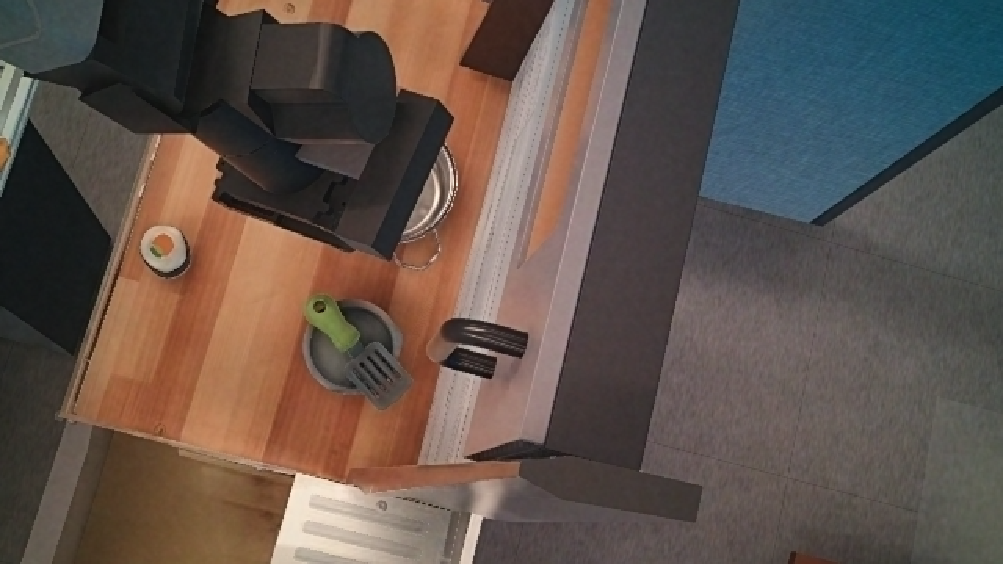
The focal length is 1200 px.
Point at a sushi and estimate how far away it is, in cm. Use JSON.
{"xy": [170, 246], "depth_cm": 84.3}
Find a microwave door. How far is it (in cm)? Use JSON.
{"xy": [557, 259], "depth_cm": 42.0}
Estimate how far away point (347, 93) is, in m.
0.590
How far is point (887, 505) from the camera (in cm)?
147.9
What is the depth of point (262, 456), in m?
0.857
